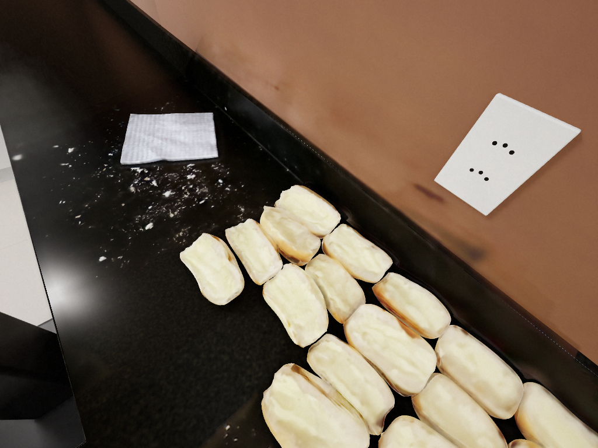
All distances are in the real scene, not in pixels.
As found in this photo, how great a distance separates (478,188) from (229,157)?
50.5 centimetres

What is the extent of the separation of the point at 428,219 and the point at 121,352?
480 millimetres

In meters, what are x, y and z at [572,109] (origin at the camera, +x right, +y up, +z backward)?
(0.244, 0.102, -0.221)

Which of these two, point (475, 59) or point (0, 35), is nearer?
point (475, 59)

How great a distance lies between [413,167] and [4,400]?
107.1 cm

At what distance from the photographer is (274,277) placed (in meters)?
0.396

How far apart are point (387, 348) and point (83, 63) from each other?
117.2 centimetres

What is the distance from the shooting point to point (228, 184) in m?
0.548

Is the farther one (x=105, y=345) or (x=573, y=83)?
(x=105, y=345)

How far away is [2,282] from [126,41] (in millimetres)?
1378

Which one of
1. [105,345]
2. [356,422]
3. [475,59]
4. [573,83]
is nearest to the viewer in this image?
[573,83]

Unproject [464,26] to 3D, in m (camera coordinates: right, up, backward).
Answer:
(0.167, 0.200, -0.251)

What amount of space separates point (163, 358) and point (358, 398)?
10.36 inches

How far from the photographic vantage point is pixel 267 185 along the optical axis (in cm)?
55.9

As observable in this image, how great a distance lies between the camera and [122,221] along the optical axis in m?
0.460

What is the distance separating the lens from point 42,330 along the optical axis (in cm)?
75.3

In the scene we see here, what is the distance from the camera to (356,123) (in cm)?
40.6

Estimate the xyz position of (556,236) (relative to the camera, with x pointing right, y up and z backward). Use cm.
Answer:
(28.3, -1.4, -27.3)

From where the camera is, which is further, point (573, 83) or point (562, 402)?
point (562, 402)

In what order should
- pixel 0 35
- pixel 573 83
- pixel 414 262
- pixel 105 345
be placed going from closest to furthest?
pixel 573 83 → pixel 105 345 → pixel 414 262 → pixel 0 35

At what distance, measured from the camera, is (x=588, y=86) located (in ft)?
0.684

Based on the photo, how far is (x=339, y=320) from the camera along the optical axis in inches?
14.92

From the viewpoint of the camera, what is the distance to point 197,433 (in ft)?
0.968
